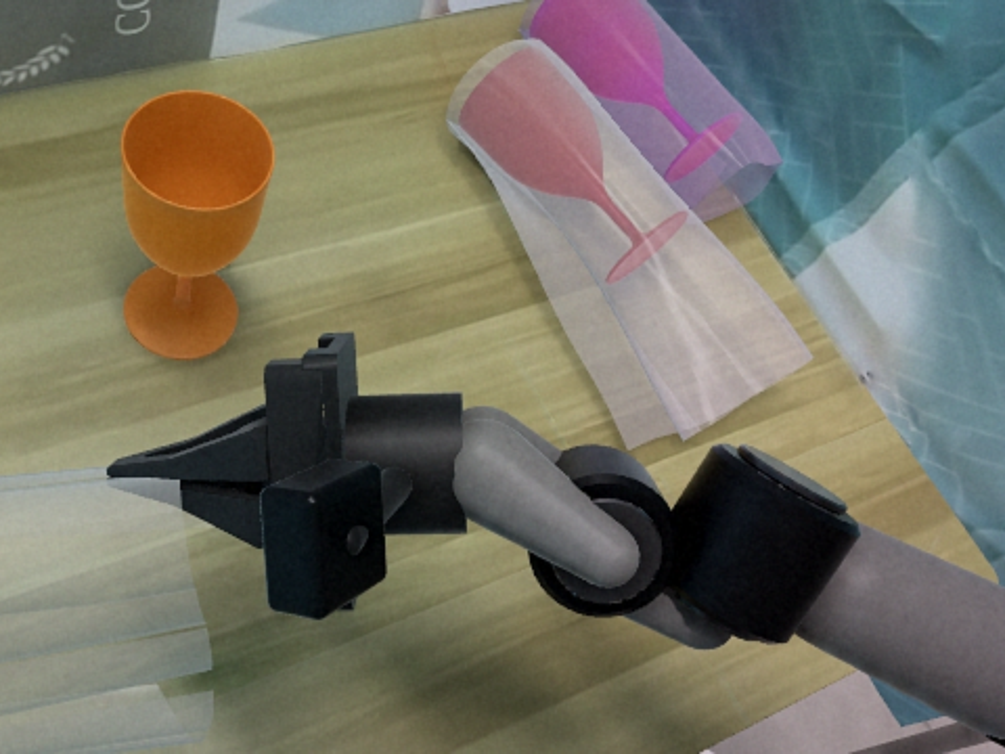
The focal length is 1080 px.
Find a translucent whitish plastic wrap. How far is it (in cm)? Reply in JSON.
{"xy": [520, 120], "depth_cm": 77.3}
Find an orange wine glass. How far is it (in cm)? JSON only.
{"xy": [185, 179], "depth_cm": 65.3}
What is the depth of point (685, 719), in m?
0.665
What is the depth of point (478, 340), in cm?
76.5
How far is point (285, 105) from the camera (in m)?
0.830
